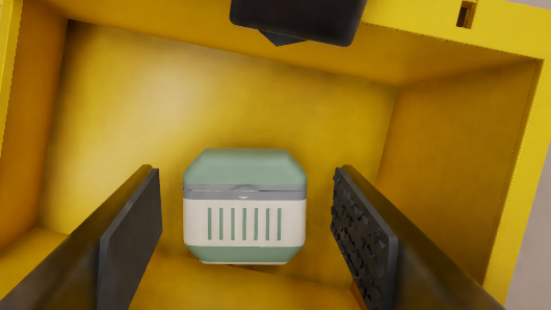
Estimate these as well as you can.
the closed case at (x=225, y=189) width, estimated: 4.5 cm.
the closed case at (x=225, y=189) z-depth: 13.4 cm.
